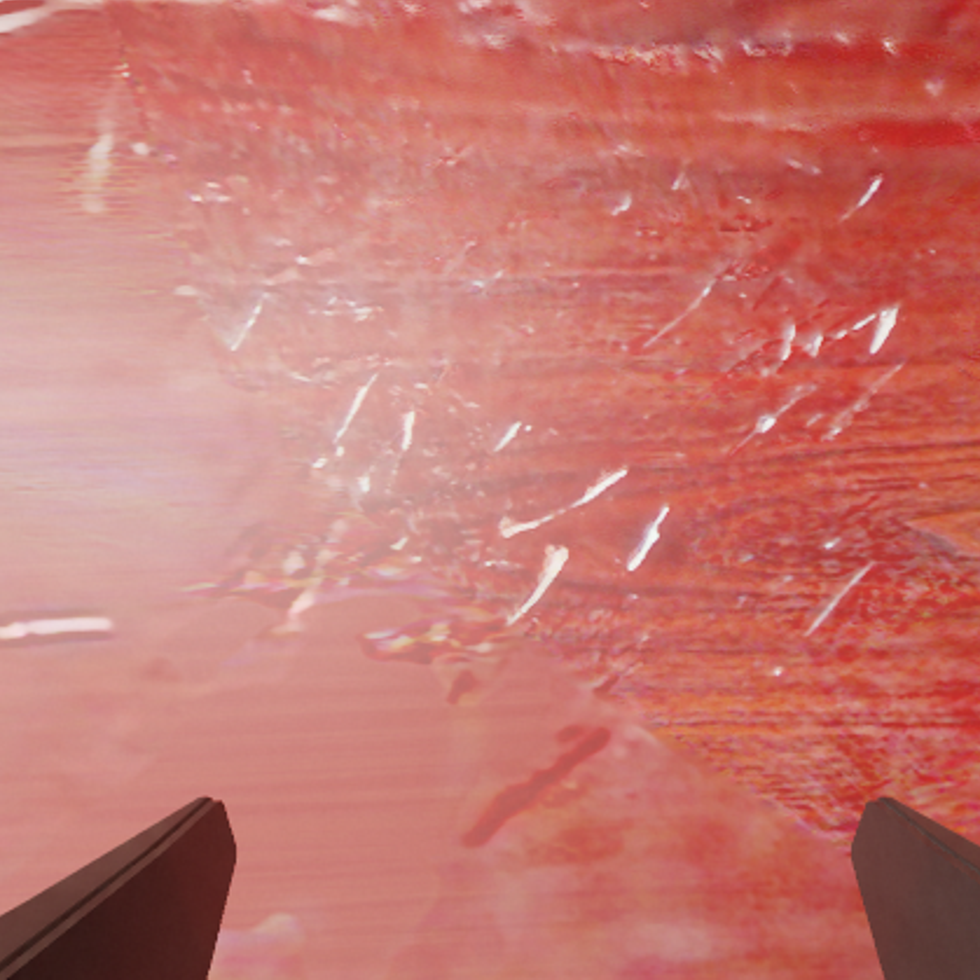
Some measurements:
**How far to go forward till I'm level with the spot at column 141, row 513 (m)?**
Looks like 0.198 meters.

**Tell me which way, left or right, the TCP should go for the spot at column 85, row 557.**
That's left.

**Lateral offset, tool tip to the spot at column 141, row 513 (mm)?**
From here, 136 millimeters left.

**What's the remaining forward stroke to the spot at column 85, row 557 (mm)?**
It's 186 millimeters.

